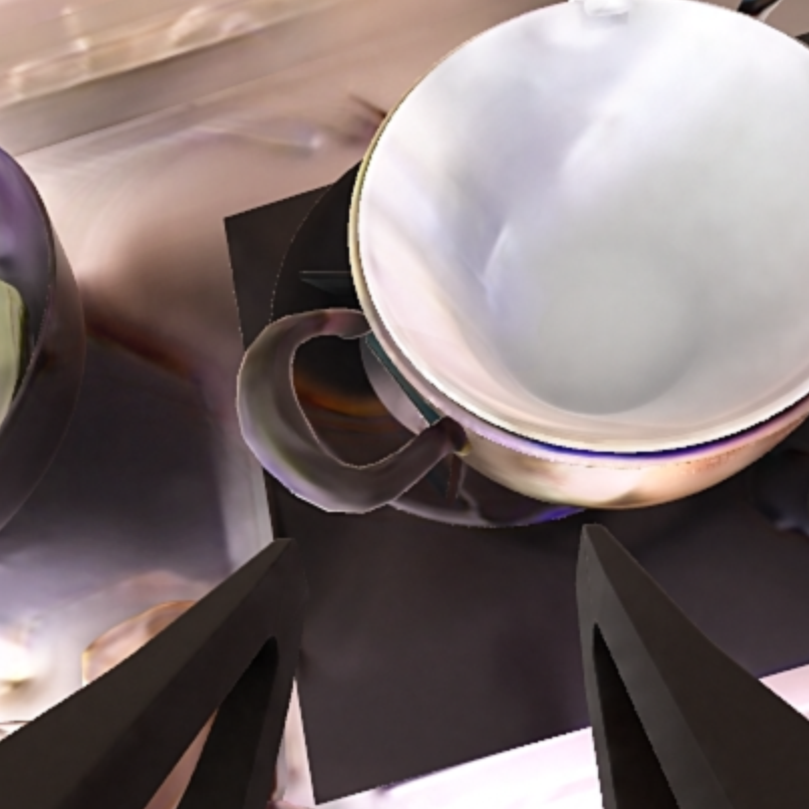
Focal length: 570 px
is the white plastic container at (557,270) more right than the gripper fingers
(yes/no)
Yes
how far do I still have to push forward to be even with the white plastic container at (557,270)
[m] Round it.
0.21 m
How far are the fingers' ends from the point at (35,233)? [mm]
418 mm
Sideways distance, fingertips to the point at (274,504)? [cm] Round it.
12 cm left
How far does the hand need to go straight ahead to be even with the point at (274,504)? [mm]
193 mm
